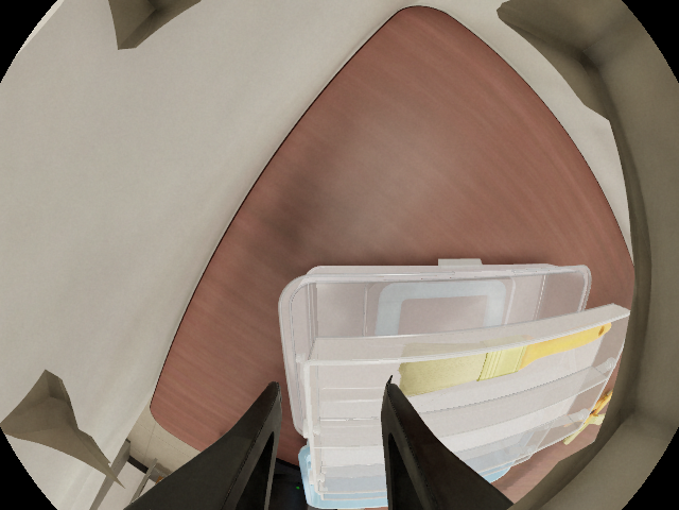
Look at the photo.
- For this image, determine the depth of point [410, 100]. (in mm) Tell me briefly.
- Looking through the camera, point [410, 100] is about 176 mm away.
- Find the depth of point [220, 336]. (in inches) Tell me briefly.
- Point [220, 336] is at a depth of 8.7 in.
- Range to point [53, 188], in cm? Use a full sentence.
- Seen from the camera, point [53, 188] lies at a depth of 1.1 cm.
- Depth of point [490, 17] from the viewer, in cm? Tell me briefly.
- Point [490, 17] sits 12.6 cm from the camera.
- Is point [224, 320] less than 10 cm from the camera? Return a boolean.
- False
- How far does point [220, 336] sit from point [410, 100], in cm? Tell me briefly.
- The 3D distance between point [410, 100] and point [220, 336] comes to 26.3 cm.
